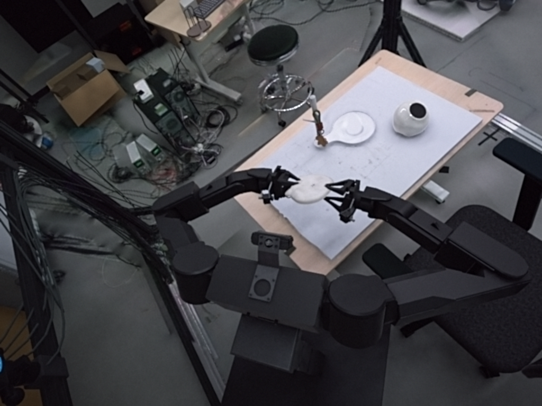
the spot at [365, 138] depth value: 1.30 meters
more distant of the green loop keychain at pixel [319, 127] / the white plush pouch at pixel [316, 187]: The green loop keychain
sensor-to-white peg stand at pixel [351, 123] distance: 1.35 meters
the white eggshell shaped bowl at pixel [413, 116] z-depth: 1.20 meters
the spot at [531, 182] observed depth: 1.07 meters
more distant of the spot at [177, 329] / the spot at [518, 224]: The spot at [177, 329]
